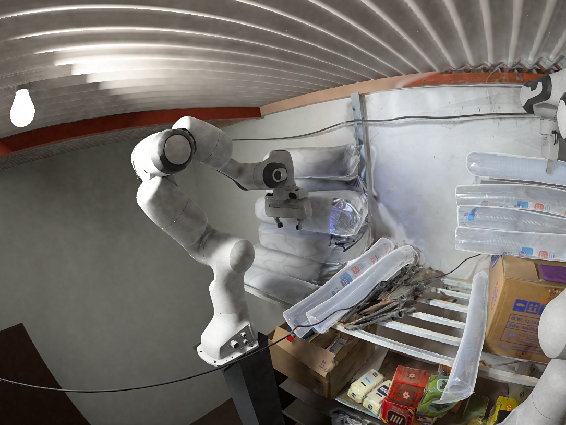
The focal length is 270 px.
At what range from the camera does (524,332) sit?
1.569 feet

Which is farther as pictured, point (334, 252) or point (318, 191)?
point (318, 191)

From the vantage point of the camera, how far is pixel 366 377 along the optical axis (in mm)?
1106

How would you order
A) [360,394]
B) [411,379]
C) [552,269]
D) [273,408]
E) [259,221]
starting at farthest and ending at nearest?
[259,221], [360,394], [273,408], [411,379], [552,269]

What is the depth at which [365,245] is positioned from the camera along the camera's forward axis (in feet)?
3.62

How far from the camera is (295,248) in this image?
45.50 inches

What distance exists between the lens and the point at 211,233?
76.1 centimetres

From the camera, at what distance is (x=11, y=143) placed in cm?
62.9

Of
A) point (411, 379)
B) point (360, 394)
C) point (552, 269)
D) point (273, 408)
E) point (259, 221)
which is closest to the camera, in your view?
point (552, 269)

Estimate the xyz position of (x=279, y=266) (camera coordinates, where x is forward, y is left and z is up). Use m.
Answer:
(1.215, 0.014, -0.248)

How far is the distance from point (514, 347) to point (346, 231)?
2.368 ft

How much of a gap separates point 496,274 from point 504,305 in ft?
0.53

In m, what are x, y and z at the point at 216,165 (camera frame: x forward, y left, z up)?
(0.731, 0.186, 0.133)

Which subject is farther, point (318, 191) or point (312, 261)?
point (318, 191)

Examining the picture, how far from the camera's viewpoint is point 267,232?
49.78 inches

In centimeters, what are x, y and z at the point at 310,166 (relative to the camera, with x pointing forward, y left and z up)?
(117.9, -12.1, 20.3)

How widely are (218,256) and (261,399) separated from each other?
63.6 centimetres

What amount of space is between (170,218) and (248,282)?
68.5 cm

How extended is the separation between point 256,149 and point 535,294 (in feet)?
5.34

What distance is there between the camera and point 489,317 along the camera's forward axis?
1.990ft

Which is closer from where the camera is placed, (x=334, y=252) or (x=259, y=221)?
(x=334, y=252)

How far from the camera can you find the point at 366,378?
1098mm

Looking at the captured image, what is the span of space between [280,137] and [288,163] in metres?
0.67
